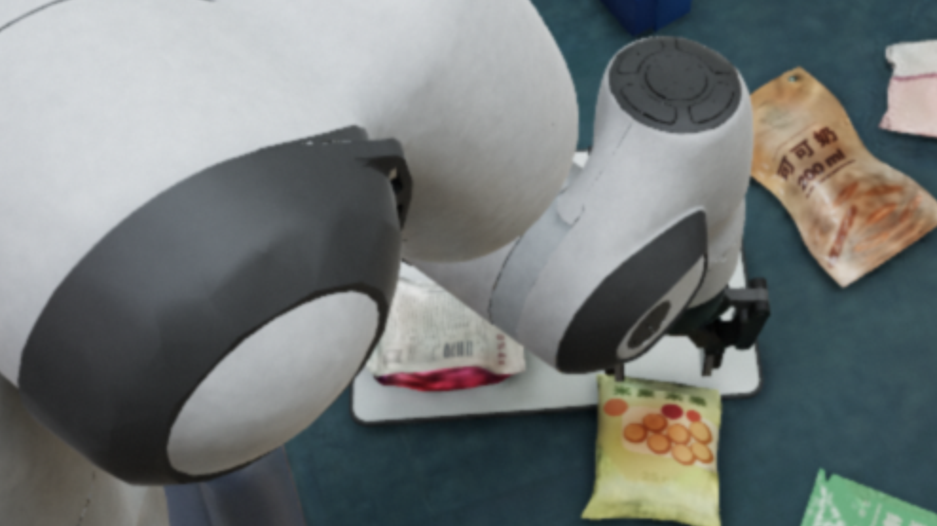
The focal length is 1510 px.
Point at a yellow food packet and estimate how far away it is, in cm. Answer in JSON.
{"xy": [640, 473], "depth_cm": 106.2}
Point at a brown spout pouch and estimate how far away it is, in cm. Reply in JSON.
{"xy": [831, 160], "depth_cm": 121.2}
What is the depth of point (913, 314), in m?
1.16
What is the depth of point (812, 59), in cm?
128.6
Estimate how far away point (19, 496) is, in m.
0.46
